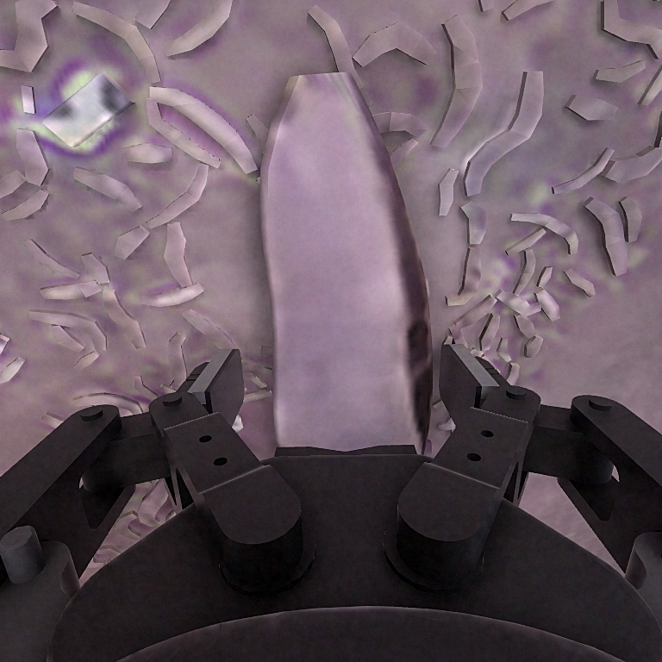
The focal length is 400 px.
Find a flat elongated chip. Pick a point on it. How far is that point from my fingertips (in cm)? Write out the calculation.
Where the fingertips would meet: pixel (340, 367), depth ≈ 15.4 cm
Flat elongated chip: pixel (356, 295), depth ≈ 12.7 cm
Ahead = object depth - fingertip depth = 12.7 - 15.4 = -2.7 cm
Right of the fingertips ≈ 0.4 cm
Down from the fingertips ≈ -2.6 cm
Straight-line distance = √(ahead² + right² + down²) = √((-2.7)² + 0.4² + (-2.6)²) = 3.8 cm
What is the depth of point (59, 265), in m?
0.134
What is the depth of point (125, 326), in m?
0.148
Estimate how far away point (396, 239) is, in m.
0.118
